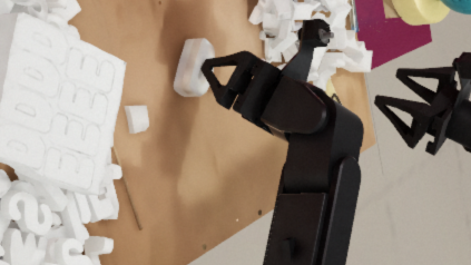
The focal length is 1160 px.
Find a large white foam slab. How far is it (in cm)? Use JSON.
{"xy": [32, 106], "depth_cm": 111.8}
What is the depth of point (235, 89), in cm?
129.4
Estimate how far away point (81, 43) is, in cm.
116.7
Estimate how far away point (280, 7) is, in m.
1.497
